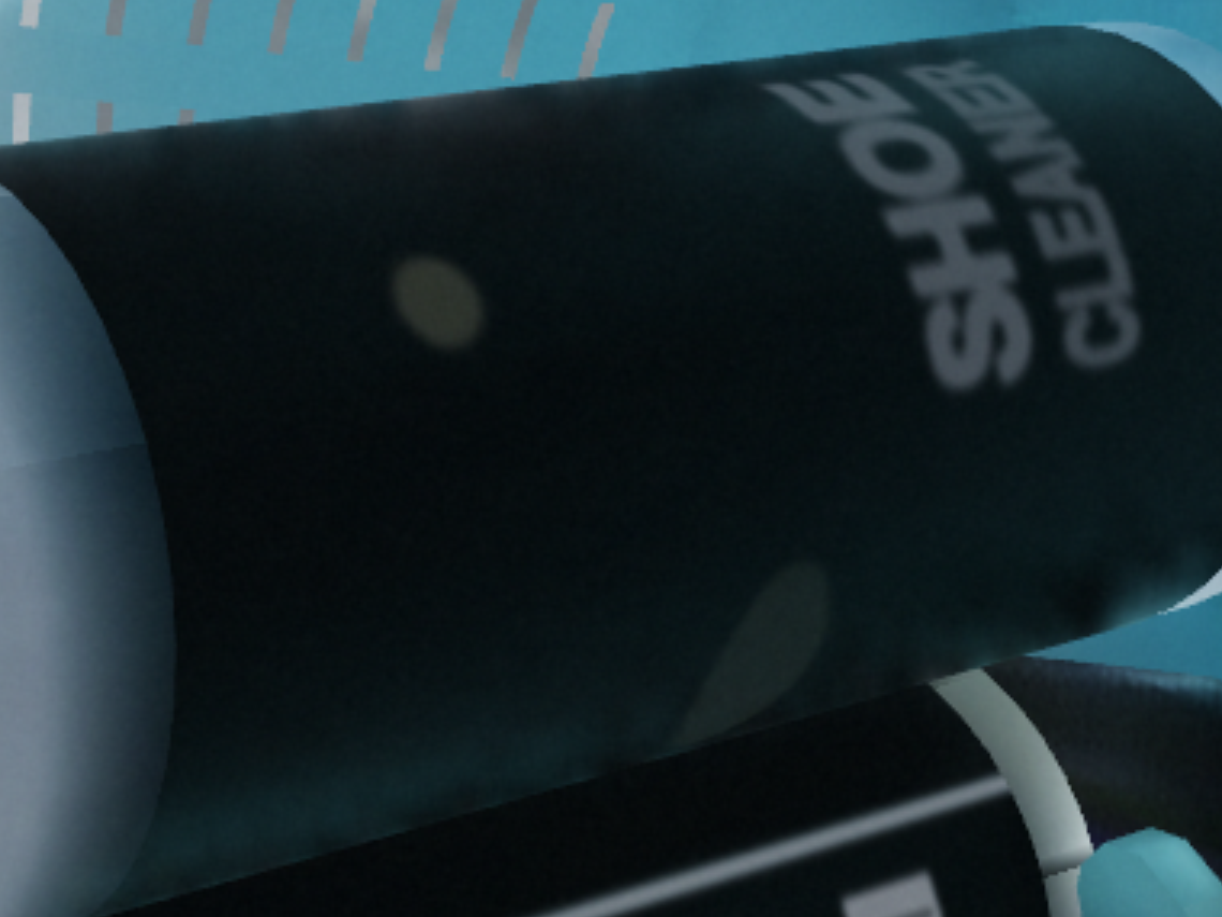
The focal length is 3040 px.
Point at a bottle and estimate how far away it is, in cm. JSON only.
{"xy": [336, 593], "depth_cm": 18.8}
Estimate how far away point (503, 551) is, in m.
0.195
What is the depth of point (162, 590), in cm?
18.0
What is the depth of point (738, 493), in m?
0.206
